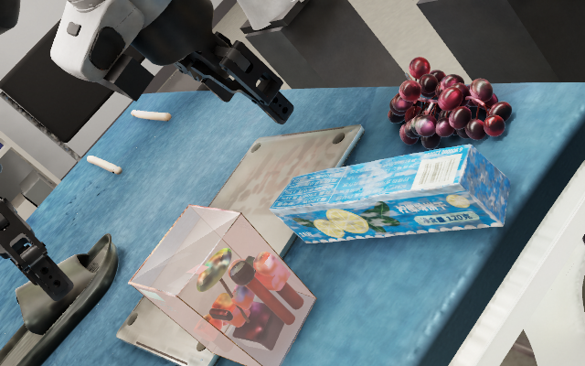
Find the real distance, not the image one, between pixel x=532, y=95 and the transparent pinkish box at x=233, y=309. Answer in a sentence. It's about 0.302 m.
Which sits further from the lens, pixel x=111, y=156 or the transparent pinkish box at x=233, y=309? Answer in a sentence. Pixel x=111, y=156 is the more distant one.
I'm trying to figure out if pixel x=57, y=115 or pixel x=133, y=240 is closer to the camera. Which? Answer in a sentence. Pixel x=133, y=240 is closer.
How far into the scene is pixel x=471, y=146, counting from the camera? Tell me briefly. Maybe 0.493 m.
